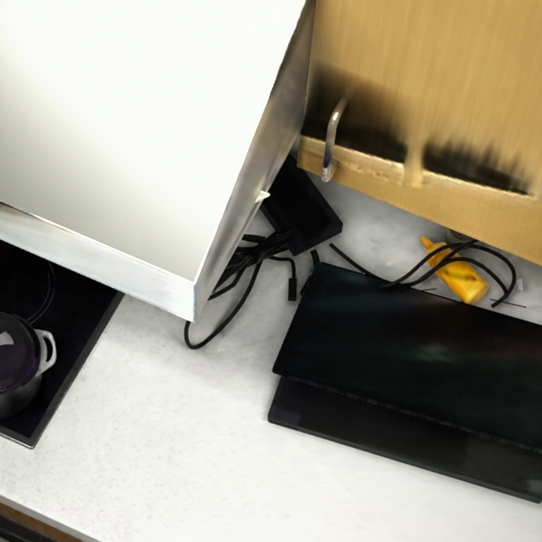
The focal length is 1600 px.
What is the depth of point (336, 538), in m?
1.929
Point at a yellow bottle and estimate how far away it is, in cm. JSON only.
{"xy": [454, 276], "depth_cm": 208.1}
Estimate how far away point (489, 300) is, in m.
2.105
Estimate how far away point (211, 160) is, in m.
1.363
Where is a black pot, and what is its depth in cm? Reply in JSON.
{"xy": [17, 402], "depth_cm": 194.8}
